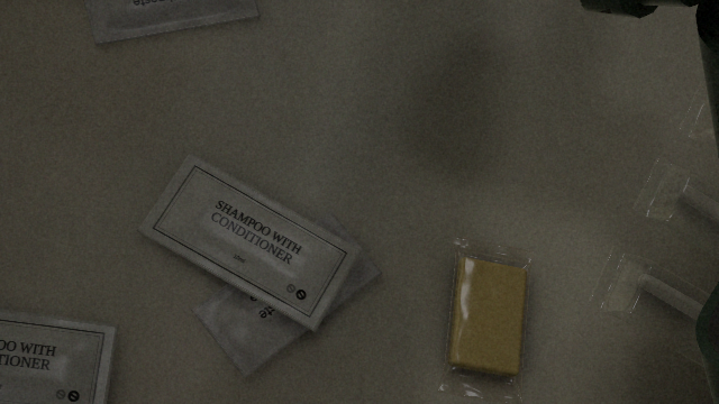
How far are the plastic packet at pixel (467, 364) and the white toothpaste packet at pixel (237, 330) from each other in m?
0.107

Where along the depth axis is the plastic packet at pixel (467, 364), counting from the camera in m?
0.516

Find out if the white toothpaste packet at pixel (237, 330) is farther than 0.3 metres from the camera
yes

